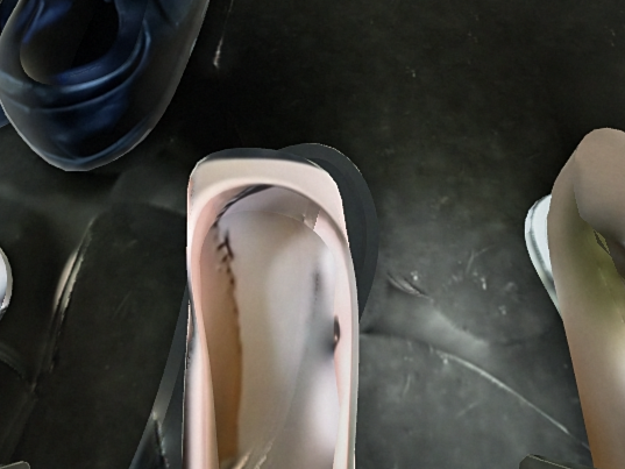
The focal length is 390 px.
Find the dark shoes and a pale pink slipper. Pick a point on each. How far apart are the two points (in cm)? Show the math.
Dark shoes: at (68, 28), depth ≈ 25.9 cm
Pale pink slipper: at (300, 298), depth ≈ 19.5 cm
Offset in the image plane ≈ 22.0 cm
Depth offset = 25.9 - 19.5 = 6.4 cm
Total distance = √(offset in the image plane² + depth offset²) = √(22.0² + 6.4²) = 22.9 cm
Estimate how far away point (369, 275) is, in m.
0.21
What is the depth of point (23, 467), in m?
0.07
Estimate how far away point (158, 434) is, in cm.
17.4
